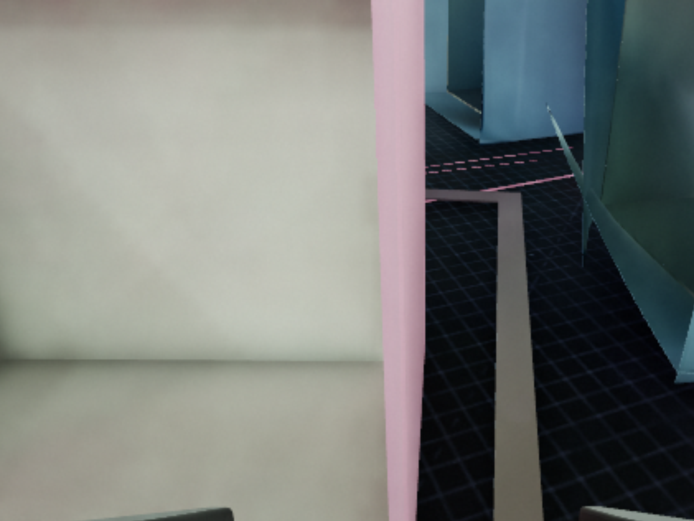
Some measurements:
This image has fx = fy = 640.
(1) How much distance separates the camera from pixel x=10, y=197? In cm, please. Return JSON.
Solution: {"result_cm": 22}
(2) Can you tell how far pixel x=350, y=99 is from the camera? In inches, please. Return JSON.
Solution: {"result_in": 7}
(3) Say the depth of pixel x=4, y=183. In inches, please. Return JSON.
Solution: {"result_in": 9}
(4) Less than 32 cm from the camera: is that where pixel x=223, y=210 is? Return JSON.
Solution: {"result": true}
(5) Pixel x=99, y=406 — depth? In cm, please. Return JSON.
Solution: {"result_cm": 23}
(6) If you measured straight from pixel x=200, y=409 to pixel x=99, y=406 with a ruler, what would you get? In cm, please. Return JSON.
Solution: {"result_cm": 3}
